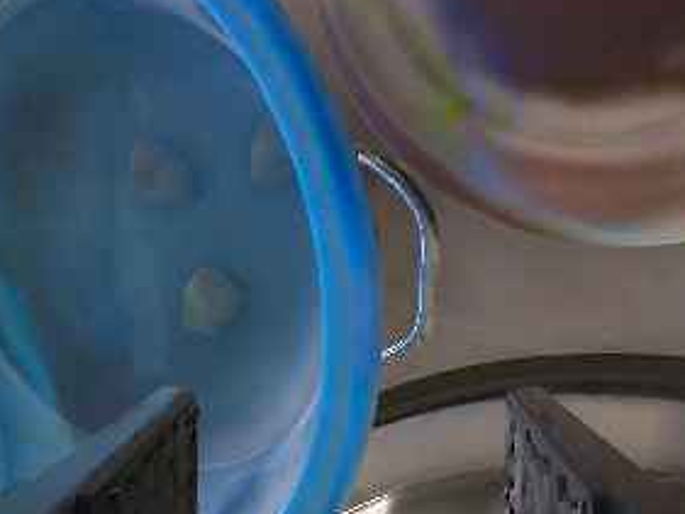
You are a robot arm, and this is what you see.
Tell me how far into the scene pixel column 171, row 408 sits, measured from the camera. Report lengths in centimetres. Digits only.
12.4

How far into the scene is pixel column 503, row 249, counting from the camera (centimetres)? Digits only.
33.0

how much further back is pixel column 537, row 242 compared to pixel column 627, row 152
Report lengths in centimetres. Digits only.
12.8

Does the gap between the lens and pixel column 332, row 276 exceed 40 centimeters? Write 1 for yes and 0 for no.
0

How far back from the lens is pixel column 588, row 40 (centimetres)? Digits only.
19.7

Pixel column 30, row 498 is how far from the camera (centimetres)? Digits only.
8.2

